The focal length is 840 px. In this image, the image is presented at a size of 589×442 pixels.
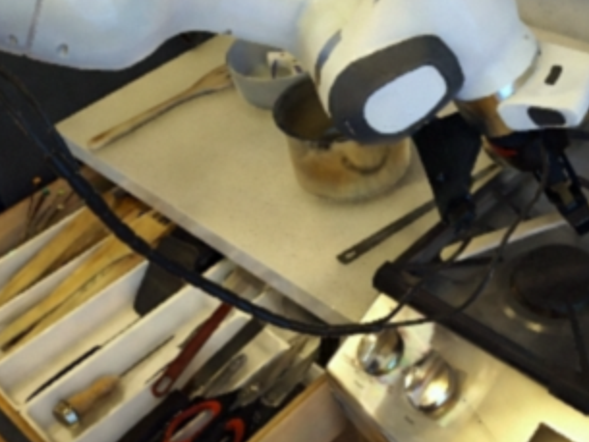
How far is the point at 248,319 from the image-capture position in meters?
1.116

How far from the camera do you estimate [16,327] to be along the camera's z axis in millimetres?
1227

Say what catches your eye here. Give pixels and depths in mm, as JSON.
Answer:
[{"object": "black stove grate", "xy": [562, 383], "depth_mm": 747}]

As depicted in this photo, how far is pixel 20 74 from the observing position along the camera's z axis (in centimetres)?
128.8

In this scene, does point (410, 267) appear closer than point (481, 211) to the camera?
Yes

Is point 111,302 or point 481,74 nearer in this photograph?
point 481,74

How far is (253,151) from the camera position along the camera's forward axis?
120.4 centimetres

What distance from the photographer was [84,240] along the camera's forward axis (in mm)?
1325

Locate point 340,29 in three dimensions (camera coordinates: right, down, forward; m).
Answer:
(0.038, -0.155, 0.686)

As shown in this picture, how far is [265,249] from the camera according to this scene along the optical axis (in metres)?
1.042

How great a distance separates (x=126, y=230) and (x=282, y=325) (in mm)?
169

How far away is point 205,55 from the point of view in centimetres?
144.1

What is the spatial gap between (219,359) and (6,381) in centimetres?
29.3

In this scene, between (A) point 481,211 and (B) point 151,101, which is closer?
(A) point 481,211

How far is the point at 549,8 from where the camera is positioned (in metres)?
1.276

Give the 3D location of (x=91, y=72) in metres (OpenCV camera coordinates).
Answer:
(-0.310, -0.230, 1.362)

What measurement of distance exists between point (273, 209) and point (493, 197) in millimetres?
291

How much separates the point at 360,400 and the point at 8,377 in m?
0.537
